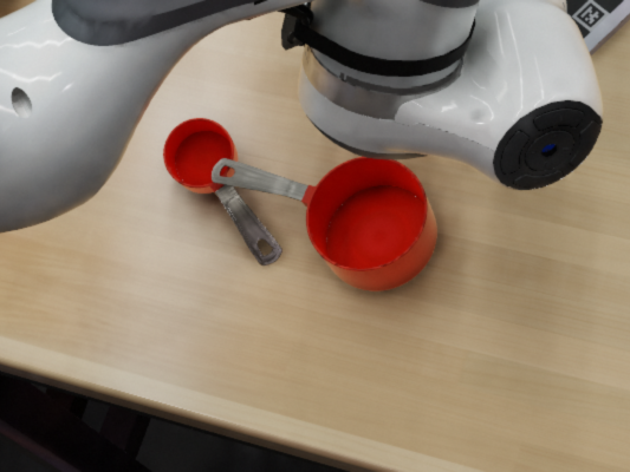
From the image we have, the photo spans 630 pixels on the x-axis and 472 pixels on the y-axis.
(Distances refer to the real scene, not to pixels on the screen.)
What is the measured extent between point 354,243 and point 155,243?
0.155 meters

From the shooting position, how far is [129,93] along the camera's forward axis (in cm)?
87.6

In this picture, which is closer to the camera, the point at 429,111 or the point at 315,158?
the point at 429,111

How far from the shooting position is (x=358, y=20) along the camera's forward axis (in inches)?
36.94

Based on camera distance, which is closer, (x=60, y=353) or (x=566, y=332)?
(x=566, y=332)

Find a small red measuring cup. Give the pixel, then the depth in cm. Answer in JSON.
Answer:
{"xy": [202, 137], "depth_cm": 126.4}

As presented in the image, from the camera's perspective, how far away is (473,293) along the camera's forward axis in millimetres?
1178

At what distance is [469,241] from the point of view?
1.193 metres

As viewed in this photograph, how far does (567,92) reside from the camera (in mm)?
956

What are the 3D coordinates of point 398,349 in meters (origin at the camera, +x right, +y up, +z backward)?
(0.059, -0.081, -1.176)

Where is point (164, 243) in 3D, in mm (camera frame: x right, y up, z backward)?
(-113, -6, -1254)

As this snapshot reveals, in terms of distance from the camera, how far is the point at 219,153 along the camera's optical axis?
1.261 m

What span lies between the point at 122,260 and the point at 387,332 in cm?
21.6

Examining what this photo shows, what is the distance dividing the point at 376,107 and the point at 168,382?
33.2cm

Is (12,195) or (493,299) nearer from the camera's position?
(12,195)

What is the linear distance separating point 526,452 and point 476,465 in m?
0.035

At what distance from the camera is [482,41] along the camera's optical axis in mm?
994

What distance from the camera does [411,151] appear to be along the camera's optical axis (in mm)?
996
